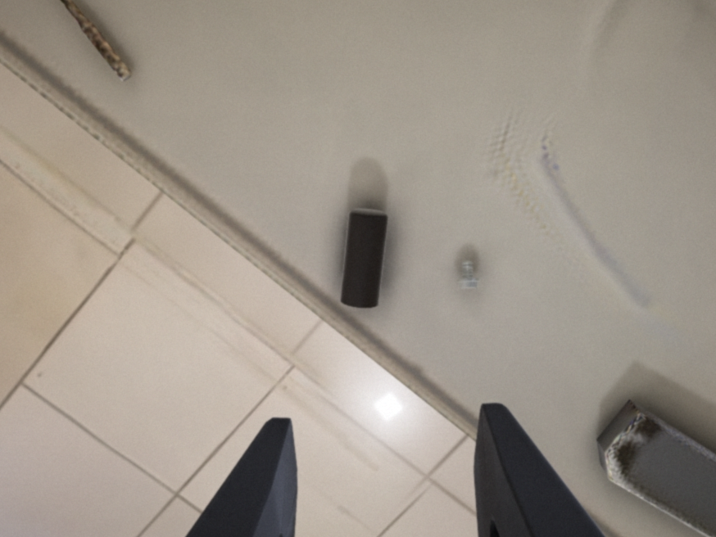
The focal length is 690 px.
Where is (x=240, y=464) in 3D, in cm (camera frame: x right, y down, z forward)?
(-1.4, 2.4, 8.3)

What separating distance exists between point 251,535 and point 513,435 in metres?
0.033

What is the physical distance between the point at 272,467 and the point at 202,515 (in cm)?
1.1

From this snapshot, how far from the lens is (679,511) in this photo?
0.182 meters

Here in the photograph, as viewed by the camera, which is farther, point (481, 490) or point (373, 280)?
point (373, 280)

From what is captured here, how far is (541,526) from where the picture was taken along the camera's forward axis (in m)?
0.066

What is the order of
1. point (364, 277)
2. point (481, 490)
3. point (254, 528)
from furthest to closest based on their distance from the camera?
point (364, 277), point (481, 490), point (254, 528)

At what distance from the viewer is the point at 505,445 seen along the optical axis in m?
0.081

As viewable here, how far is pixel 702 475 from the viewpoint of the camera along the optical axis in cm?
17.9

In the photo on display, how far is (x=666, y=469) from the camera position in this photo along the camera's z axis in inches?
7.06

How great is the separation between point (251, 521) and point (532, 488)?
3.0 cm

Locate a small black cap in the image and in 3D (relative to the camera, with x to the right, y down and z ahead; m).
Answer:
(356, 273), at (0.000, 0.001, 0.169)

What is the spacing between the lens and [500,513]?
0.079 m

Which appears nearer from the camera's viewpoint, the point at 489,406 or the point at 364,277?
the point at 489,406

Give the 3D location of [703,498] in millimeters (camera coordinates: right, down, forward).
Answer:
(92, 61, 181)

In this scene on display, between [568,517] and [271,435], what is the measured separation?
40mm

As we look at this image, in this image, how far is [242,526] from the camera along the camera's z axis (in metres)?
0.071

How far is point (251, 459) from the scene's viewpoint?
3.32 inches
